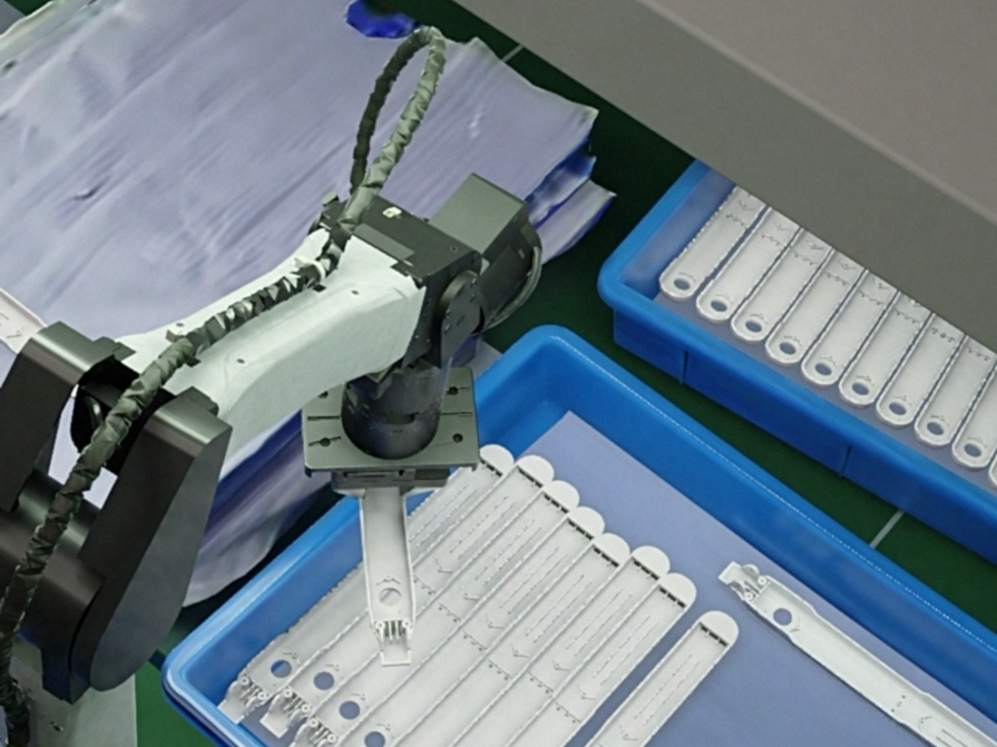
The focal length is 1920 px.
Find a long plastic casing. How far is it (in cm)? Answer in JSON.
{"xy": [628, 591], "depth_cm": 128.8}
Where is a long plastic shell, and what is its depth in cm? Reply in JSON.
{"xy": [379, 533], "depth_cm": 117.5}
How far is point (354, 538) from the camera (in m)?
1.250
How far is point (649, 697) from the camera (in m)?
1.245
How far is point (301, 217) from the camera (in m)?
1.353
